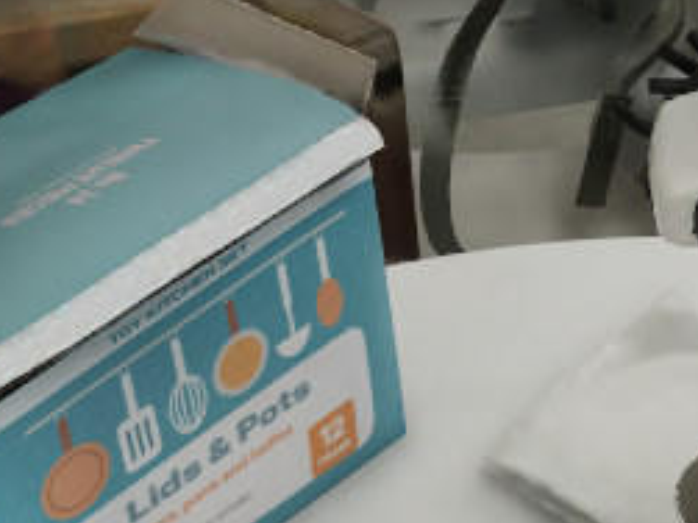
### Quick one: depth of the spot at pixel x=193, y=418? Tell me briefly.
About 101.6 cm.

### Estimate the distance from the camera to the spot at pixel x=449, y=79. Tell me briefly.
The spot at pixel x=449, y=79 sits about 156.5 cm away.

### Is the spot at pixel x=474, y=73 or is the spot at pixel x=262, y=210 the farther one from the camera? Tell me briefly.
Farther: the spot at pixel x=474, y=73

